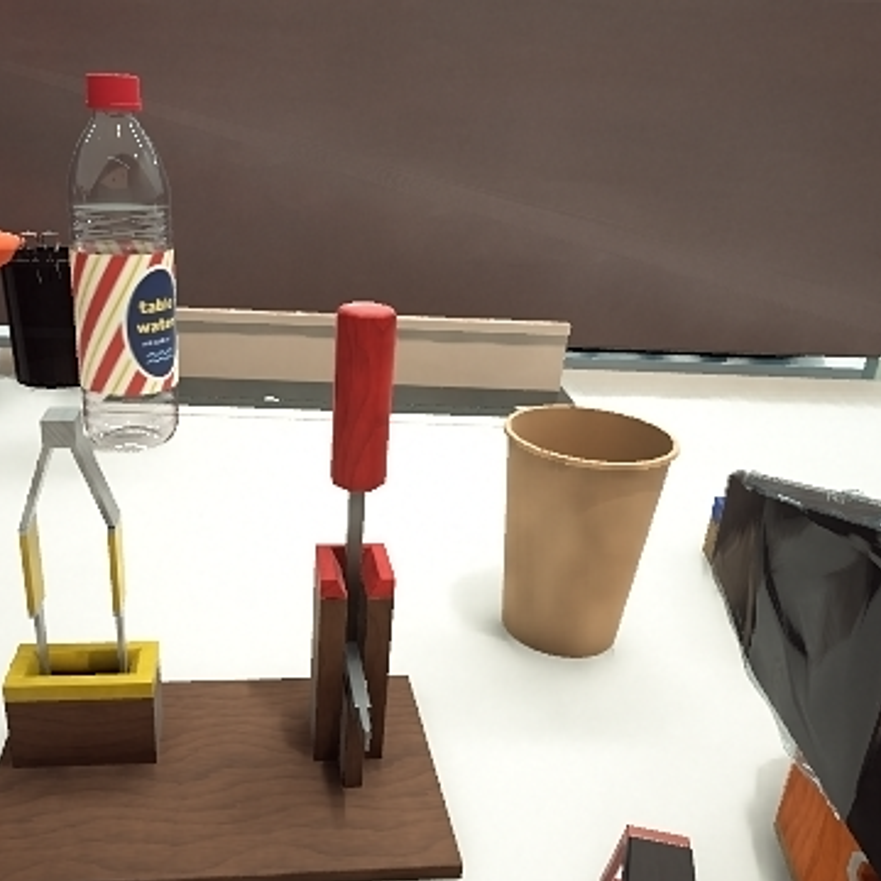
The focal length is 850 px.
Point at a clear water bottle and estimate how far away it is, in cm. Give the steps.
Pixel: (118, 312)
Endpoints: (114, 110), (130, 450)
Apparent size = √((130 − 114)² + (450 − 110)²) = 340 px
Real size ≈ 20.6 cm
Depth = focal length × real size ÷ apparent size = 850 × 20.6 ÷ 340 = 51.5 cm
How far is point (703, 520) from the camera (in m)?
0.50
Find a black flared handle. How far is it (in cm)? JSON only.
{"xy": [666, 874], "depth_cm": 21.6}
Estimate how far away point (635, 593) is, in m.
0.42
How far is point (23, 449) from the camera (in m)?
0.56
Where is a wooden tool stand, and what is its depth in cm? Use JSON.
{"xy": [157, 772], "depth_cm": 28.8}
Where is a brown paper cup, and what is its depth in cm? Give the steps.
Pixel: (564, 586)
Endpoints: (588, 658), (592, 406)
Apparent size = √((592 − 588)² + (658 − 406)²) = 252 px
Real size ≈ 11.1 cm
Depth = focal length × real size ÷ apparent size = 850 × 11.1 ÷ 252 = 37.4 cm
